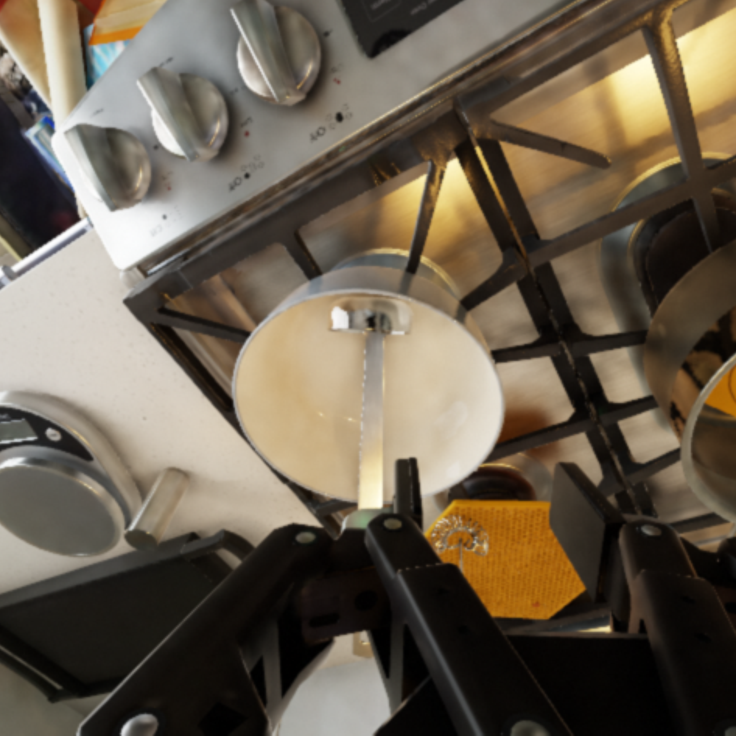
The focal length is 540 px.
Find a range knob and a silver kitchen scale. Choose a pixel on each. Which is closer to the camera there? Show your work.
Range knob: pixel (106, 151), depth: about 35.4 cm
Silver kitchen scale: pixel (11, 450), depth: about 53.8 cm
Depths: 35.4 < 53.8
Answer: range knob
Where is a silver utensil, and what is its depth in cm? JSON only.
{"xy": [346, 316], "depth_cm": 33.1}
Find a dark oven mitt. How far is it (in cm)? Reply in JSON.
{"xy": [0, 148], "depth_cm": 100.4}
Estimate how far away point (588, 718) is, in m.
0.073
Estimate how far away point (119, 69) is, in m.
0.359
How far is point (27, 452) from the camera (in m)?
0.537
